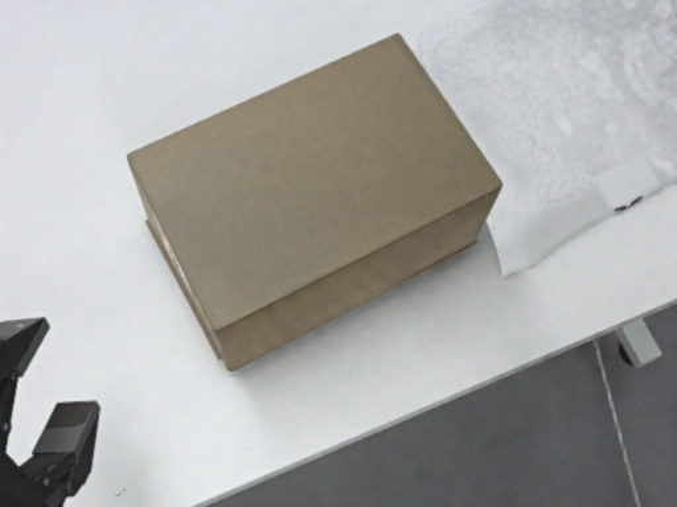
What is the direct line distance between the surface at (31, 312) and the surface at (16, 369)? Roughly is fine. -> Roughly 0.24 metres.
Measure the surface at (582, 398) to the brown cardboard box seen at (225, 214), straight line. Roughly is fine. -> Looks like 1.05 metres.
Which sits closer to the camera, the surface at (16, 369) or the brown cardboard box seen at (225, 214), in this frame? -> Going with the surface at (16, 369).
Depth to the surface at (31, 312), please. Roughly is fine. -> Somewhere near 0.69 metres.
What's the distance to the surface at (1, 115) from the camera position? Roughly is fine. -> 0.75 metres.
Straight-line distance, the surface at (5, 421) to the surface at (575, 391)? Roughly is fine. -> It's about 1.20 metres.
